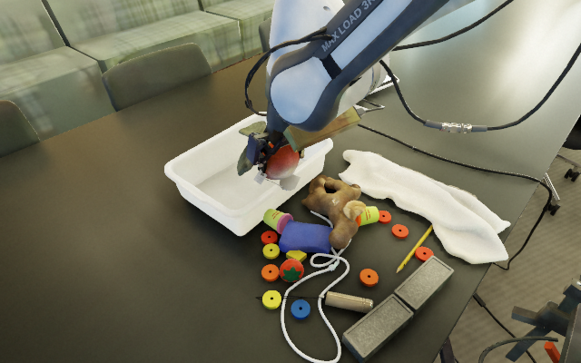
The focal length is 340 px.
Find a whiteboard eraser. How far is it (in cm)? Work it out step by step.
Pixel: (356, 337)
Endpoints: (350, 351), (404, 304)
Size in pixels = √((404 - 350)² + (351 - 304)²) = 72 px
True size ≈ 12.8 cm
Distance from the camera = focal length × true size / size in pixels = 340 × 12.8 / 72 = 60.4 cm
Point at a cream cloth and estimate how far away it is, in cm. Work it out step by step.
Pixel: (410, 188)
Endpoints: (352, 149), (508, 255)
Size in pixels = √((508 - 352)² + (255 - 149)²) = 189 px
True size ≈ 44.0 cm
Distance from the camera = focal length × true size / size in pixels = 340 × 44.0 / 189 = 79.2 cm
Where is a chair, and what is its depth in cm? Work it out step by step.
Pixel: (119, 84)
Endpoints: (107, 92), (203, 54)
Size in pixels = √((203 - 107)² + (92 - 54)²) = 103 px
True size ≈ 40.2 cm
Distance from the camera = focal length × true size / size in pixels = 340 × 40.2 / 103 = 132.7 cm
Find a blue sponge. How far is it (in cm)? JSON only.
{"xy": [304, 241], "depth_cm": 73.4}
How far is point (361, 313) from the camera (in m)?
0.635
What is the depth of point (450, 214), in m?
0.758
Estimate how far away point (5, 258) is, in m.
0.762
